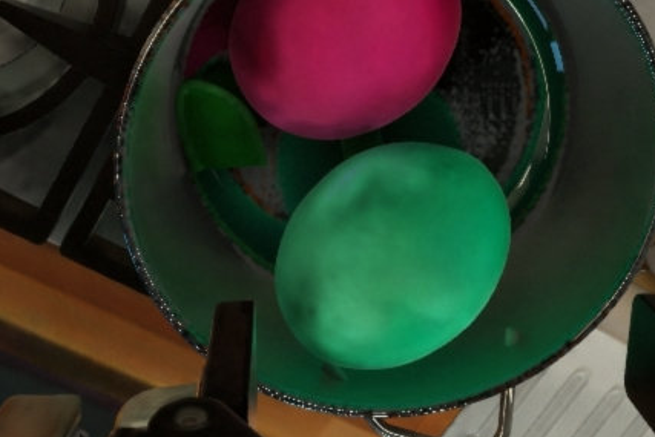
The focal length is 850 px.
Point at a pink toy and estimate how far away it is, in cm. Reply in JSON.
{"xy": [347, 36], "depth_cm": 20.2}
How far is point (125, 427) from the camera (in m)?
0.120
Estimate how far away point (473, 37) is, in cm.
24.7
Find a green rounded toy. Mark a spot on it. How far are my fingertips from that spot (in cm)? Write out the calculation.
Where the fingertips would meet: at (438, 317), depth ≈ 16.9 cm
Green rounded toy: at (353, 287), depth ≈ 20.0 cm
Forward = object depth − fingertip depth = 20.0 − 16.9 = 3.1 cm
Right of the fingertips ≈ -1.7 cm
Down from the fingertips ≈ -0.2 cm
Total distance = √(forward² + right² + down²) = √(3.1² + (-1.7)² + (-0.2)²) = 3.5 cm
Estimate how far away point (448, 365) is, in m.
0.231
